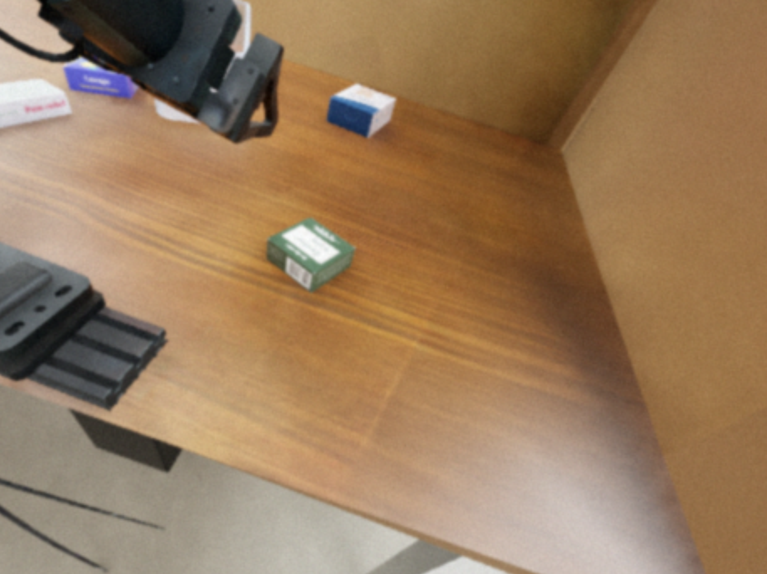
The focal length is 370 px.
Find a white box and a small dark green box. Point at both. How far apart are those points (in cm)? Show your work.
White box: at (52, 101), depth ≈ 46.1 cm
Small dark green box: at (299, 245), depth ≈ 35.4 cm
Difference in the image plane ≈ 37.2 cm
Depth difference = 46.1 - 35.4 = 10.7 cm
Total distance = sqrt(difference in the image plane^2 + depth difference^2) = sqrt(37.2^2 + 10.7^2) = 38.7 cm
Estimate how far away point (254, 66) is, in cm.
23.3
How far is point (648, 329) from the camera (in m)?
0.367
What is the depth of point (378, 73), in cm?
77.8
